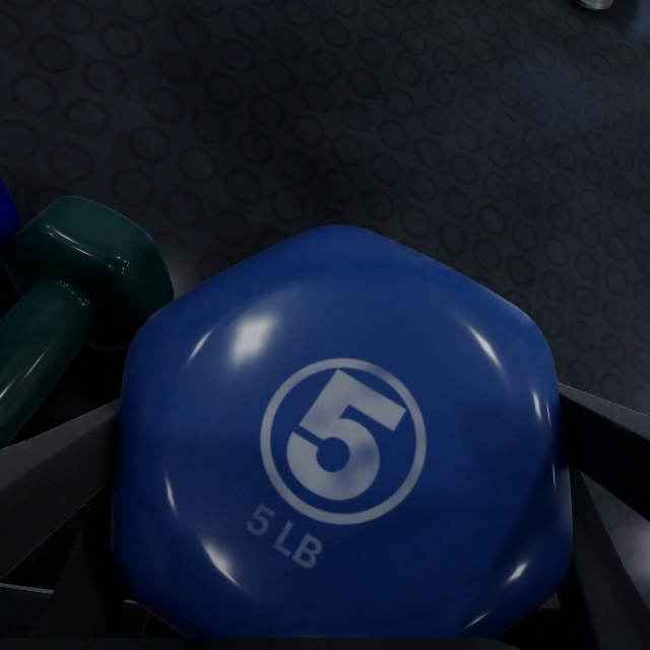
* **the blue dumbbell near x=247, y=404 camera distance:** 104 millimetres
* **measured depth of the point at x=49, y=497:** 86 millimetres
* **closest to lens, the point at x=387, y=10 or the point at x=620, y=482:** the point at x=620, y=482
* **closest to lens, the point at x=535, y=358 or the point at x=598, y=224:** the point at x=535, y=358
